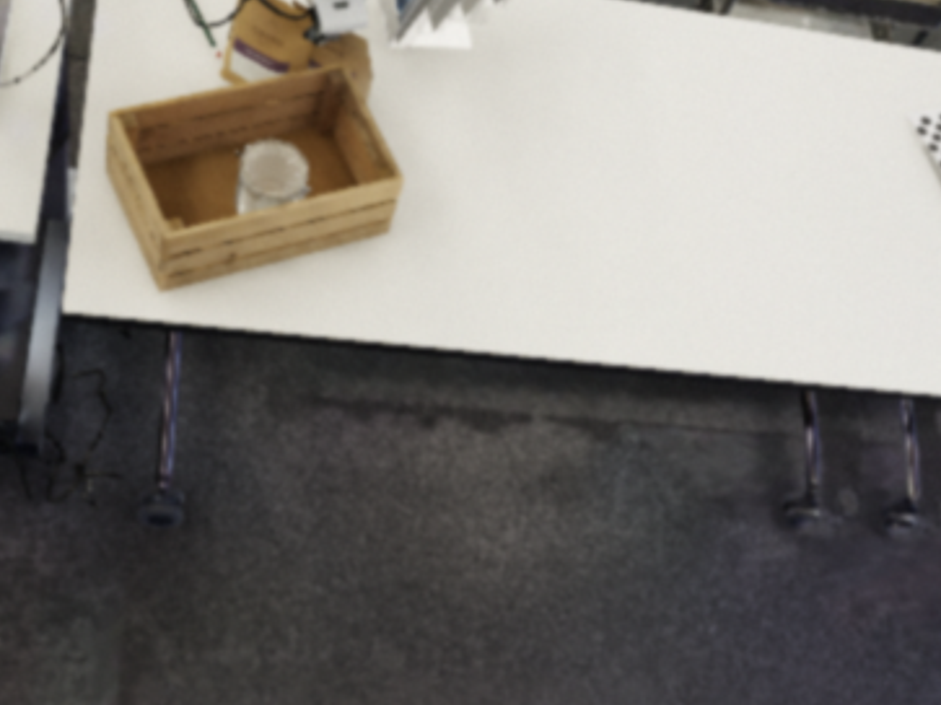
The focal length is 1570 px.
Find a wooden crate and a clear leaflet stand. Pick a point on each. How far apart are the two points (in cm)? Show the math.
Wooden crate: at (146, 167), depth ≈ 230.2 cm
Clear leaflet stand: at (434, 14), depth ≈ 249.9 cm
Offset in the image plane ≈ 48.2 cm
Depth offset = 249.9 − 230.2 = 19.7 cm
Straight-line distance = √(offset in the image plane² + depth offset²) = √(48.2² + 19.7²) = 52.1 cm
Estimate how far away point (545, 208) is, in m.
2.498
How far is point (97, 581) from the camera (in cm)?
275.3
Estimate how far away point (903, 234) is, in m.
2.706
